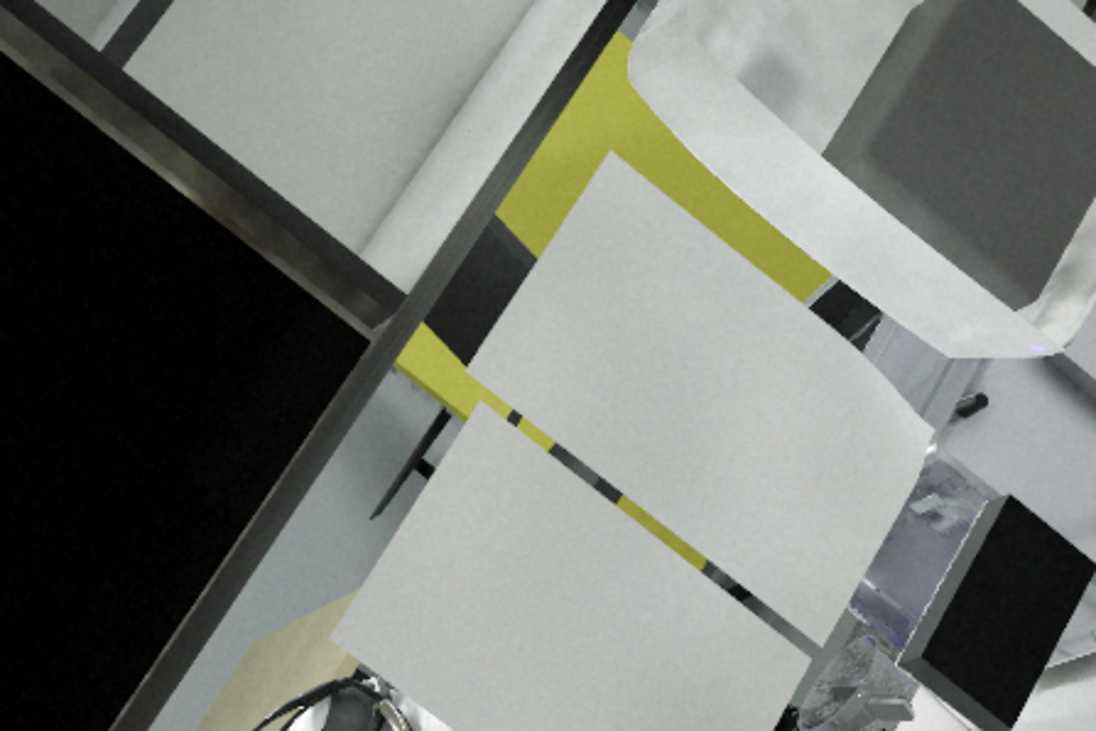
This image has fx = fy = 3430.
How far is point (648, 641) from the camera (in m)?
2.290
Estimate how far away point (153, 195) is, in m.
2.226
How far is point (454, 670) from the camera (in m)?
2.222
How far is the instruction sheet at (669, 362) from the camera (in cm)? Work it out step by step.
True size ≈ 31.4 cm
Endpoints: (537, 260), (888, 532)
Apparent size = √((888 − 537)² + (532 − 260)²) = 444 px
Distance = focal length × true size ÷ apparent size = 3430 × 31.4 ÷ 444 = 242.6 cm
